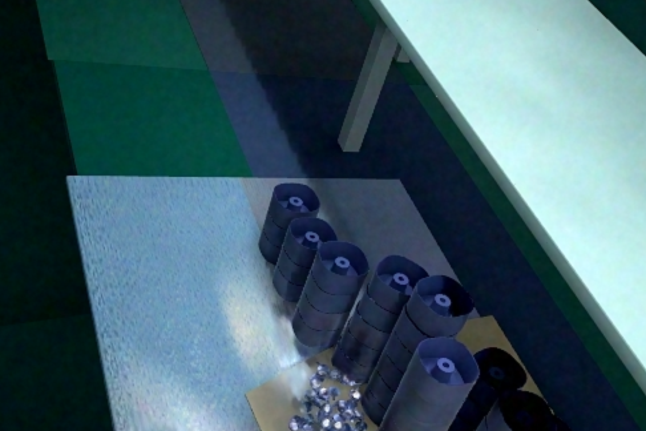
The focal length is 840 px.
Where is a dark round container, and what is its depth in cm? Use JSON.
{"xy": [444, 301], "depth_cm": 119.4}
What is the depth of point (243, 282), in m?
1.467
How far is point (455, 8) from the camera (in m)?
1.337
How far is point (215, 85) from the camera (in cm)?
191.2
